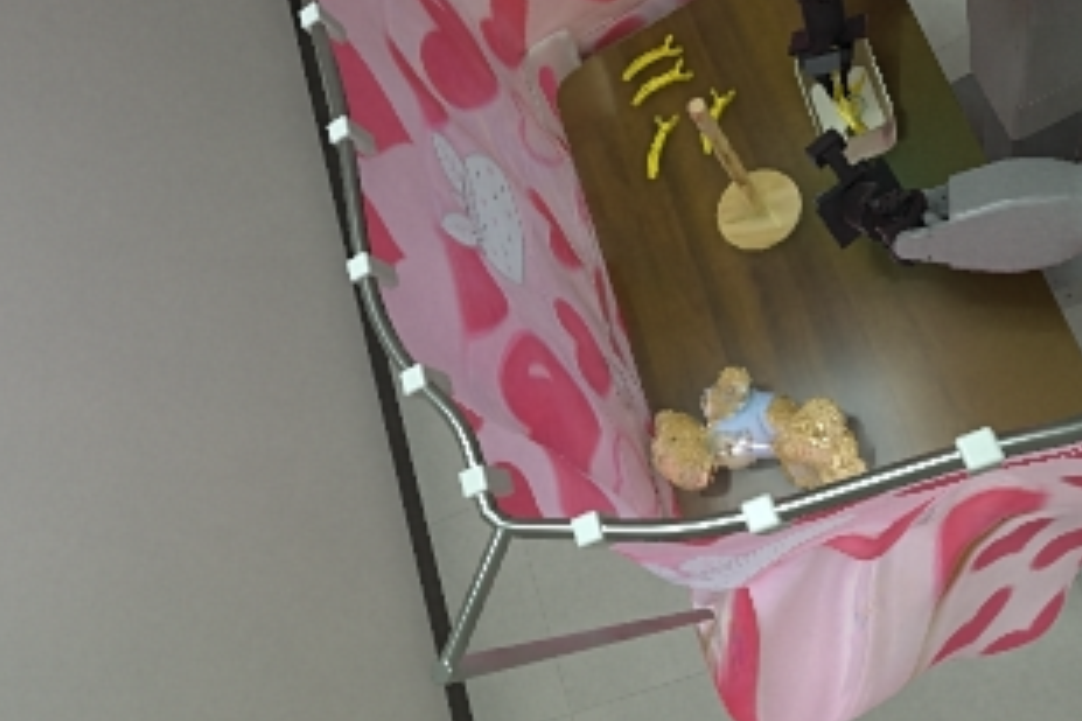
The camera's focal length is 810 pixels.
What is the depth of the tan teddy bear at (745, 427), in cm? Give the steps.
Actual span: about 27.5 cm
Opposite edges: (654, 427), (847, 427)
Span in the image = 847 - 654 = 193 px
Depth = focal length * actual span / span in the image = 810 * 27.5 / 193 = 115.4 cm
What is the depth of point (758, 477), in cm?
122.3
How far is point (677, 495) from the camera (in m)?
1.27
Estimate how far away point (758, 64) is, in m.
1.35
